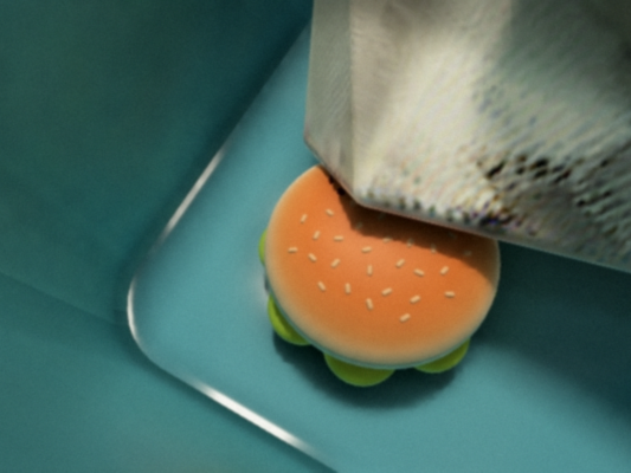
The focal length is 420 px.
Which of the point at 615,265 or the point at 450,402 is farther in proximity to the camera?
the point at 450,402

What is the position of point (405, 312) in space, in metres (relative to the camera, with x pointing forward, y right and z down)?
(0.083, 0.018, 0.015)

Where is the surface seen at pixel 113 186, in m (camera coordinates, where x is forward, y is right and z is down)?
(0.100, -0.050, -0.012)

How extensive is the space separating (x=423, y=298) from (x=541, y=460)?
0.167 ft

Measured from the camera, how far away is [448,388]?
10.4 centimetres

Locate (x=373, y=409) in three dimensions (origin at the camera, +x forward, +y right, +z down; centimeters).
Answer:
(10.2, 1.4, 4.2)

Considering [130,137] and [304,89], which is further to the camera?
[304,89]

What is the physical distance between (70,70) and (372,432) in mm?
103

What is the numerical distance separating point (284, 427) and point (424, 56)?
0.09 metres

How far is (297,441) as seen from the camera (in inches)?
3.89

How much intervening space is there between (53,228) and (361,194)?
0.07 meters

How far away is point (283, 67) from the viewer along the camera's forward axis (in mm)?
149

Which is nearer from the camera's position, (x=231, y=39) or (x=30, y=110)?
(x=30, y=110)

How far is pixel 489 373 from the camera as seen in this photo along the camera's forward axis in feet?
0.35

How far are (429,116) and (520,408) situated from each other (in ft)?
0.24

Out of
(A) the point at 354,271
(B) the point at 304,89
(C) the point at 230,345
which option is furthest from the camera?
(B) the point at 304,89

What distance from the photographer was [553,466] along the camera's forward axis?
97 mm

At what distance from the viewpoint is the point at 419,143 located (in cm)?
7.5

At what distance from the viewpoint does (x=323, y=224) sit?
90mm

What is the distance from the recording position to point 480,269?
3.49 inches

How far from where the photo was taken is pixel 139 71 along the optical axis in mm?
94

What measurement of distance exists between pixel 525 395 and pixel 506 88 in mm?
74

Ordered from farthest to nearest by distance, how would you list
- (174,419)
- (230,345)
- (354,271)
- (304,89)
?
(304,89)
(230,345)
(354,271)
(174,419)
